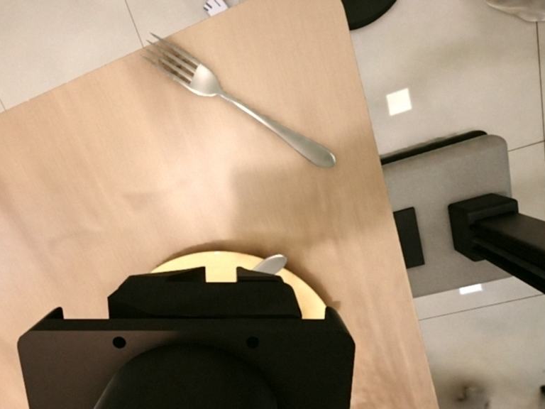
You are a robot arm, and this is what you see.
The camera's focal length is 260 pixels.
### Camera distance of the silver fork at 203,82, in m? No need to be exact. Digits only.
0.21

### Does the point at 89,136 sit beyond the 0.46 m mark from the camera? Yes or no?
no

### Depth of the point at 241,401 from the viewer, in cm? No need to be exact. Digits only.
7

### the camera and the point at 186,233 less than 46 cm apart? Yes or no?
yes

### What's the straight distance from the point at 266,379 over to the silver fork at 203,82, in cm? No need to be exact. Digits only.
21

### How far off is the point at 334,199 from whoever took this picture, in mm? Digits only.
244

